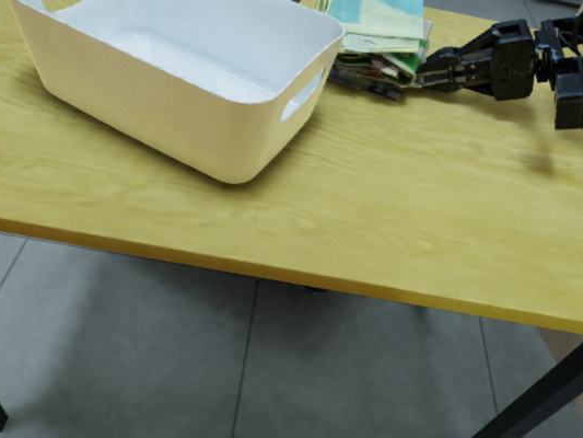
### Tell me the distance from the viewpoint to the surface at (147, 230).
approx. 0.473 meters

### Give me the depth of the surface at (410, 319).
approx. 1.355 meters

### Tell me the distance between the camera and the surface at (203, 360).
approx. 1.186 meters

### Is it the surface at (582, 156) or the surface at (60, 192) that's farther from the camera?
the surface at (582, 156)

